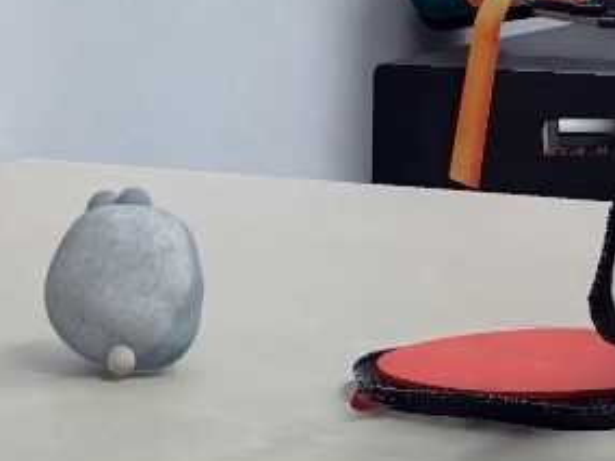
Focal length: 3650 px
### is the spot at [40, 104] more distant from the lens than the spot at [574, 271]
yes

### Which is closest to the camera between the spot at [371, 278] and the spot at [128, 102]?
the spot at [371, 278]

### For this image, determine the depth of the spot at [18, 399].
1.69 m

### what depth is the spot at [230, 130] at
2.93 m

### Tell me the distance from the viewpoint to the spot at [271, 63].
2.99 m

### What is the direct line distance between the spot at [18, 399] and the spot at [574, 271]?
0.51 m

